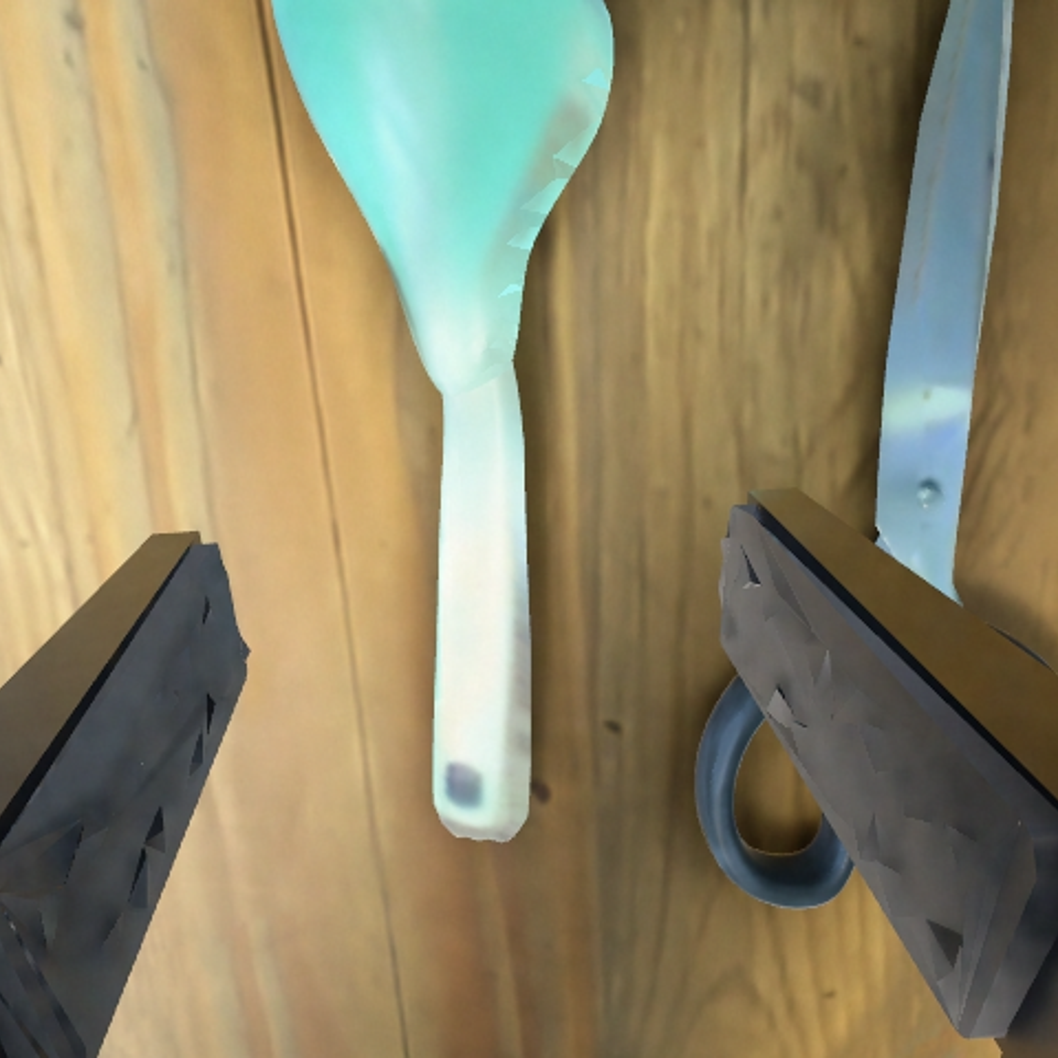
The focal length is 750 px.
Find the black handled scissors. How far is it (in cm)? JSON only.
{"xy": [935, 448], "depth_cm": 12.2}
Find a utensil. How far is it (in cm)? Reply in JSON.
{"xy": [468, 124], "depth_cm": 9.6}
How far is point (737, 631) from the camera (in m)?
0.069
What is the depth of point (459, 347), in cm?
10.5
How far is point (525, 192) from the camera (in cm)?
9.7
